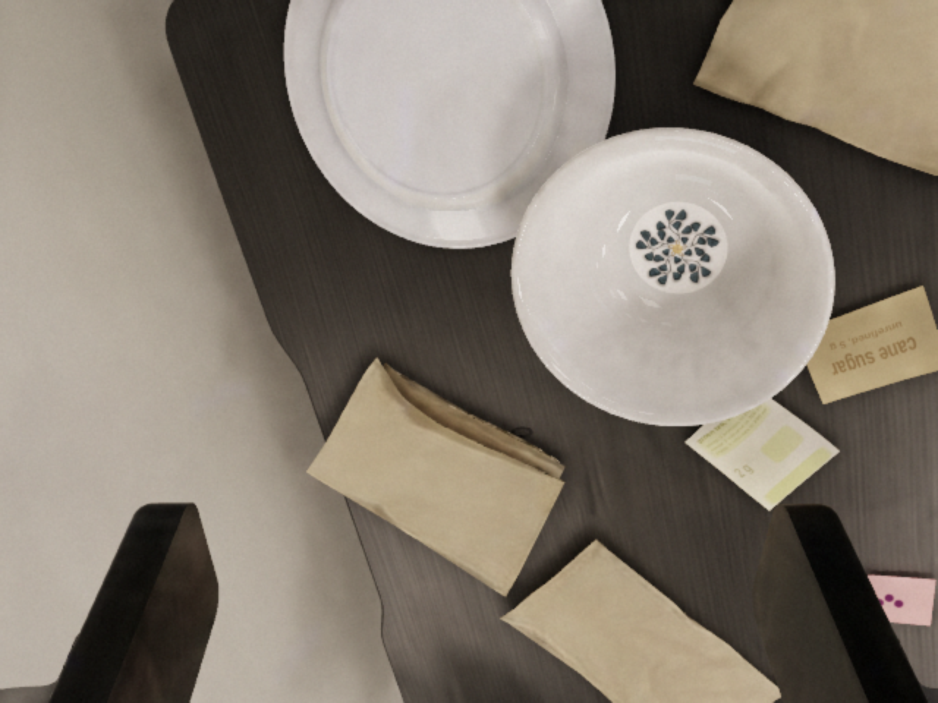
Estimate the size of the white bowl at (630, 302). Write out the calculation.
Physical span ≈ 14.5 cm
Edge pixels: (511, 276), (835, 276)
Span in the image = 835 − 511 = 324 px
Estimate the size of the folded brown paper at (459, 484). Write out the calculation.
Physical span ≈ 15.0 cm
Edge pixels: (341, 415), (539, 532)
Span in the image = √((539 − 341)² + (532 − 415)²) = 230 px
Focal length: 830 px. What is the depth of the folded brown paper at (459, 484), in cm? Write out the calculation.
Distance from the camera = focal length × physical span ÷ span in the image = 830 × 15.0 ÷ 230 = 54.1 cm
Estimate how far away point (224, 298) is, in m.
0.675
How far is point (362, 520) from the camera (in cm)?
60.3
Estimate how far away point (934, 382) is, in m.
0.425
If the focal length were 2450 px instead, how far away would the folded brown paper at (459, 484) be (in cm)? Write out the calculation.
Distance from the camera = focal length × physical span ÷ span in the image = 2450 × 15.0 ÷ 230 = 159.8 cm
